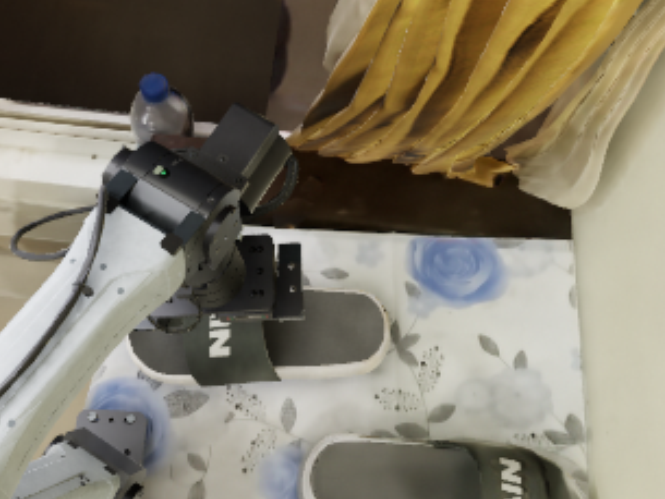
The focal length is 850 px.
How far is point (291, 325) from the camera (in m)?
0.913
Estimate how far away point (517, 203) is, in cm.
102.9
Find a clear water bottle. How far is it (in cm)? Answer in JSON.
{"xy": [164, 118], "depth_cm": 104.6}
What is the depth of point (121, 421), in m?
0.862
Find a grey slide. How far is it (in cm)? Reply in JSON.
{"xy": [443, 493], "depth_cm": 84.0}
